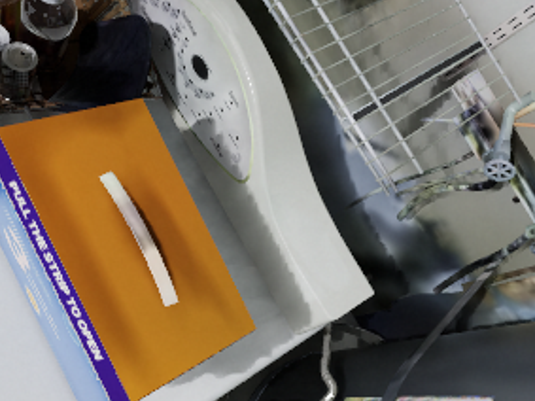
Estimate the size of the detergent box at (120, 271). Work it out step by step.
True size ≈ 28.2 cm
Edges: (44, 117), (173, 378)
Size in the image = √((173 − 44)² + (378 − 117)²) = 291 px
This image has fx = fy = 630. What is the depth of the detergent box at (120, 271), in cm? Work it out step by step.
Depth = focal length × true size / size in the image = 630 × 28.2 / 291 = 61.1 cm
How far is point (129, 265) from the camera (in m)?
0.62
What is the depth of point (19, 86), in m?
0.83
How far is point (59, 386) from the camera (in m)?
0.82
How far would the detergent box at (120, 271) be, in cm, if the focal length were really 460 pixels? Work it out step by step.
Depth = focal length × true size / size in the image = 460 × 28.2 / 291 = 44.6 cm
